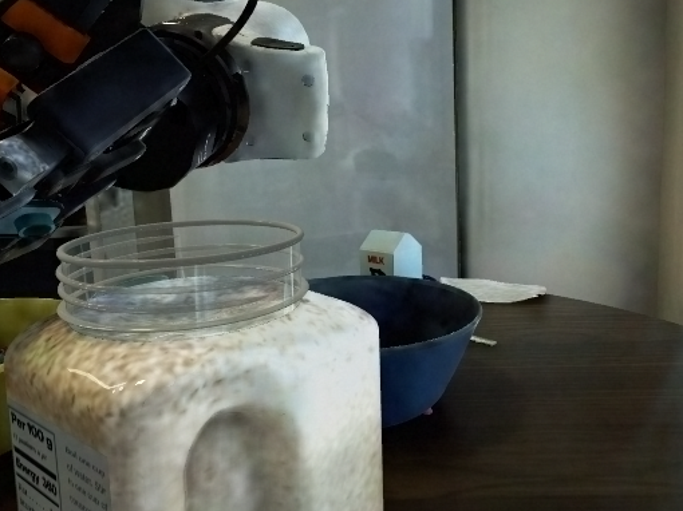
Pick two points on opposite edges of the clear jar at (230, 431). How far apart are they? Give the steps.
Real size: about 12.2 cm
Endpoints: (10, 437), (381, 428)
Size in pixels = sqrt((381 - 10)^2 + (437 - 428)^2) = 371 px
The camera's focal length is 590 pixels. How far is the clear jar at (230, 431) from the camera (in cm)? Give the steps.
Depth = focal length * real size / size in pixels = 590 * 12.2 / 371 = 19.4 cm
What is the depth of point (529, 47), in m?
1.715
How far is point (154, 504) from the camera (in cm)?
15.7
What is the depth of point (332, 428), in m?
0.193
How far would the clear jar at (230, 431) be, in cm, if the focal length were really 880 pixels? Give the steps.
Depth = focal length * real size / size in pixels = 880 * 12.2 / 371 = 28.9 cm
